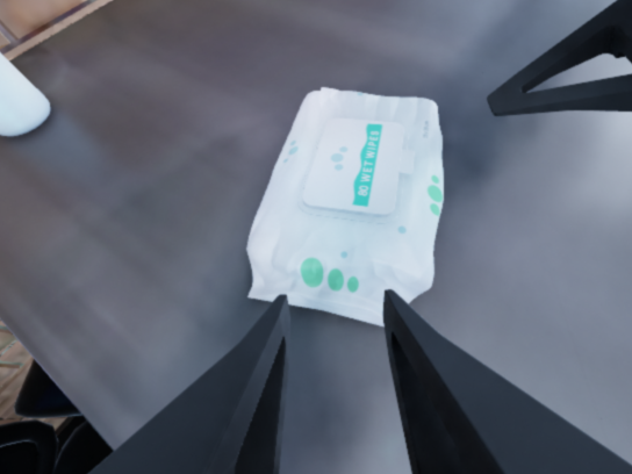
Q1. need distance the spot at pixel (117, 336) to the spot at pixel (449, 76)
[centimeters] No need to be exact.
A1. 38 centimeters

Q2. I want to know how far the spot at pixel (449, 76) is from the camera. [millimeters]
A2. 313 millimeters

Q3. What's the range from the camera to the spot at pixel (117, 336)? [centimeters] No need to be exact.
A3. 22 centimeters

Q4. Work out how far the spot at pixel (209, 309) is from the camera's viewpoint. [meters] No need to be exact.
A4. 0.23 meters

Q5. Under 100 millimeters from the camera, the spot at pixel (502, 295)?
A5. No

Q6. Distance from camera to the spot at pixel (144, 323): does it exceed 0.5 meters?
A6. No

